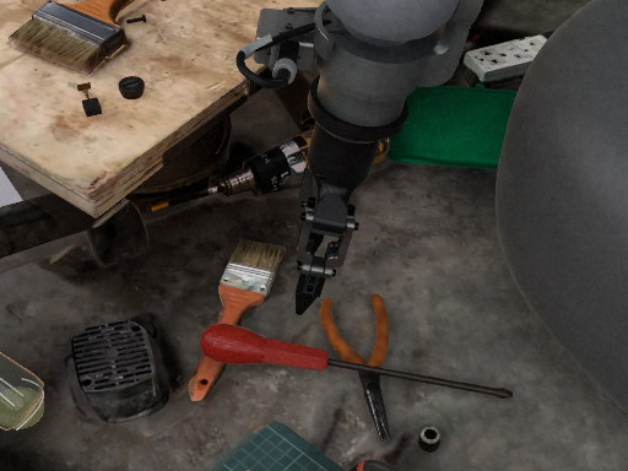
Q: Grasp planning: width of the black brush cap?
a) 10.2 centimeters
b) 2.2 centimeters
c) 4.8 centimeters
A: b) 2.2 centimeters
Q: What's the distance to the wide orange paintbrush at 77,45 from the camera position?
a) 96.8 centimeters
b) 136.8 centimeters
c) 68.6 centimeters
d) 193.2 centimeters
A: a) 96.8 centimeters
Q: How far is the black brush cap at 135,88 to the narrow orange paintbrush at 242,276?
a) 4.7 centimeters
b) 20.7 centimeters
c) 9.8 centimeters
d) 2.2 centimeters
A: b) 20.7 centimeters
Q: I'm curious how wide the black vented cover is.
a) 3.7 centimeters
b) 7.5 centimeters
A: b) 7.5 centimeters
